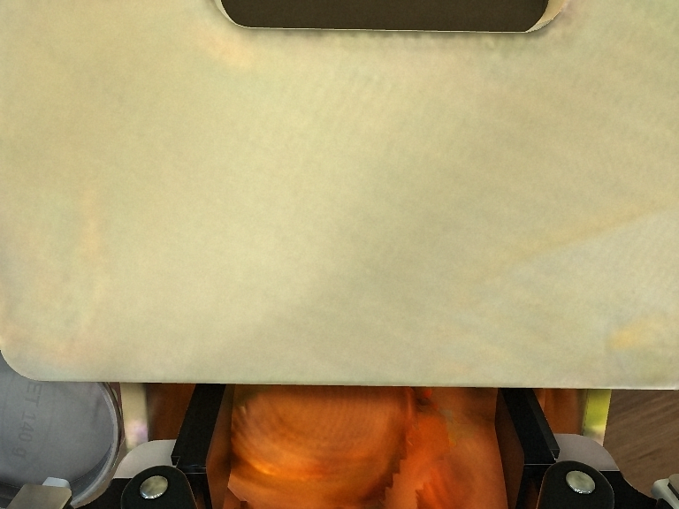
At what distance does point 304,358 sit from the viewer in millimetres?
112

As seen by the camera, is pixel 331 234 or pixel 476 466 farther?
pixel 476 466

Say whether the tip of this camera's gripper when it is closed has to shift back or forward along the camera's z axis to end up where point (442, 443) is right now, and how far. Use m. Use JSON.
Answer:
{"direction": "back", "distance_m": 0.022}

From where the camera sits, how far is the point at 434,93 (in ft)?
0.320

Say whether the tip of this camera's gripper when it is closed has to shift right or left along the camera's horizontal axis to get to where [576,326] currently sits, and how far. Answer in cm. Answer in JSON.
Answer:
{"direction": "right", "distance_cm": 4.1}

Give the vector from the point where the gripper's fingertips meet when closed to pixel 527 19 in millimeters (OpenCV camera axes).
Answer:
(57, -106, 35)

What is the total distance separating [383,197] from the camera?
0.103m

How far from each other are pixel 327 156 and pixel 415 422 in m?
0.072

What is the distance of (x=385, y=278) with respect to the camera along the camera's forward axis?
107mm

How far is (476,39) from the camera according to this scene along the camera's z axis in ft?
0.312

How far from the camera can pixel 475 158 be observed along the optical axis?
0.101m

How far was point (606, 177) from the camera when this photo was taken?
0.102 m

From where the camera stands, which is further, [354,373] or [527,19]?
[527,19]

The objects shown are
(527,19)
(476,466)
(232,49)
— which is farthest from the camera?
(527,19)

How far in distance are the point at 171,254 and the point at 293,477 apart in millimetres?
59

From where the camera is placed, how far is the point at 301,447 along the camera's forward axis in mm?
128

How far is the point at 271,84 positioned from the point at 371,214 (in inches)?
1.13

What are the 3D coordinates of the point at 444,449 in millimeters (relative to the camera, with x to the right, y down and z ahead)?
(24, 44, 129)

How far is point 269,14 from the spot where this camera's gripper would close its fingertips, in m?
0.117

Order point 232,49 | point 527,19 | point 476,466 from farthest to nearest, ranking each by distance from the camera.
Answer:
point 527,19 > point 476,466 > point 232,49

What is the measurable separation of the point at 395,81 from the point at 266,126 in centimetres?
2.4

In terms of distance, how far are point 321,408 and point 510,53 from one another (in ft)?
0.275

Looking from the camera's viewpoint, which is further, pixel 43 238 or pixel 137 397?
pixel 137 397

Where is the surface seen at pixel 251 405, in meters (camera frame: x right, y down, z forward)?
(-0.021, 0.035, 0.134)

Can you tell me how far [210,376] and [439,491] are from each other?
0.056 metres

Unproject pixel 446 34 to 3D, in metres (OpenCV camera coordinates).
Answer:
(0.018, -0.037, 0.095)

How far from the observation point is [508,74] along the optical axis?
9.7 cm
